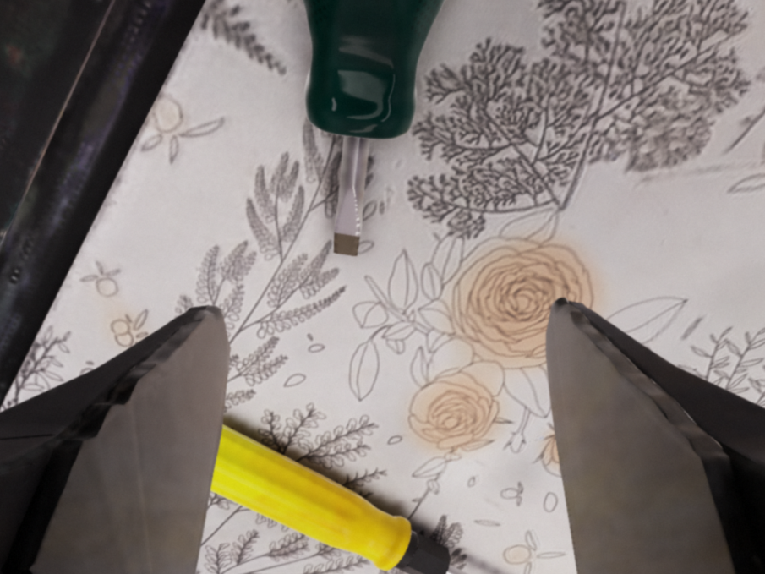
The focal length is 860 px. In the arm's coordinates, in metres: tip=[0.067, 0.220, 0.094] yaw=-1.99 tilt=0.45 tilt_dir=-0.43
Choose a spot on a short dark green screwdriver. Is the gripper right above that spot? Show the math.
Short dark green screwdriver: at (354, 17)
Going straight down, the gripper lands at: (387, 130)
Offset right in the image ≈ -0.005 m
Offset up in the image ≈ 0.032 m
Image right, in the arm's axes = (cos(yaw), sin(yaw)) = (cos(-1.99), sin(-1.99)) = (-0.407, -0.913)
Image up, in the arm's axes = (-sin(yaw), cos(yaw)) = (0.913, -0.407)
Move = offset right × image right + offset up × image up = -0.005 × (-0.407, -0.913) + 0.032 × (0.913, -0.407) = (0.031, -0.008) m
New position = tip + move = (0.067, 0.220) + (0.031, -0.008) = (0.098, 0.212) m
Distance to move = √(0.031² + (-0.008)²) = 0.032 m
Lined up (within 0.02 m)? 0.032 ≥ 0.02, so no
